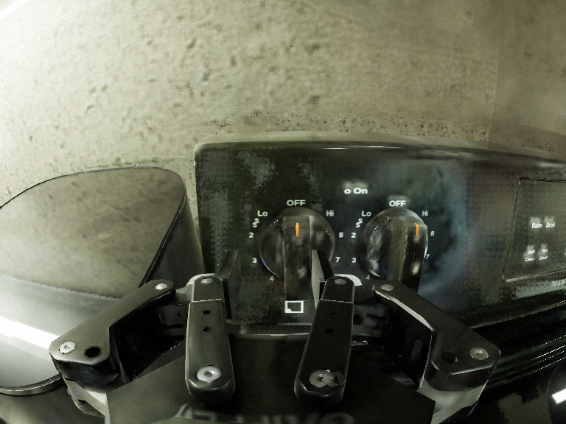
How far is pixel [491, 246] from my fingertips, in centimetres? Number only. -> 18.6
With depth held fixed, what translation aligns the gripper with pixel [362, 31], in centimetres? Number only. Count right and down as positive. -> +8.0, -18.0
In this image, is pixel [35, 11] less than 70 centimeters from the tips of the fingers? -> Yes
What advance is still needed to bring the fingertips level with pixel [362, 31], in centimetres? Number only. -> 11.7
